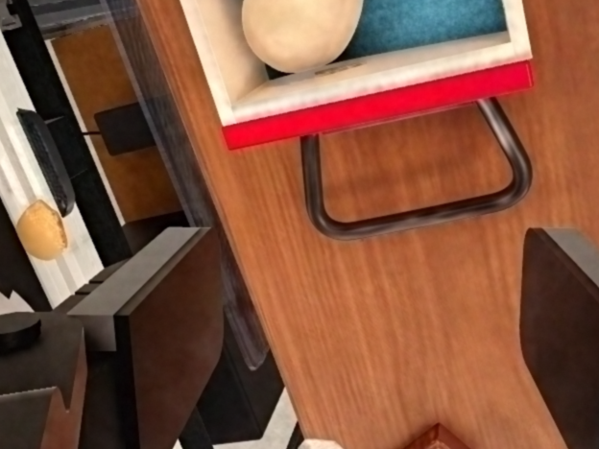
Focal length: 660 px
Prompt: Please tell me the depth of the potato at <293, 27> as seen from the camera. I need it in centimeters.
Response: 23.0 cm

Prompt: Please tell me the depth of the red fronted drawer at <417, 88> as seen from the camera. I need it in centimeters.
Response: 21.9 cm

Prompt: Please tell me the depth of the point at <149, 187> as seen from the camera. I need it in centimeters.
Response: 95.0 cm

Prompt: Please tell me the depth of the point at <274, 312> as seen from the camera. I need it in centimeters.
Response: 37.5 cm

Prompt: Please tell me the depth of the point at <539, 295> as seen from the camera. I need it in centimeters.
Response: 9.3 cm

